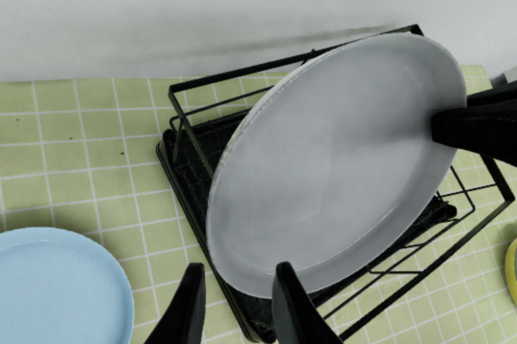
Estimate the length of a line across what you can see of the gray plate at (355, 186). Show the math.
Physical size ≈ 18.2 cm
Opposite edges: (221, 276), (448, 50)
Apparent size = √((448 - 221)² + (276 - 50)²) = 320 px
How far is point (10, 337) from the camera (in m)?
0.29
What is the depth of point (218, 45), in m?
0.40
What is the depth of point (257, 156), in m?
0.17
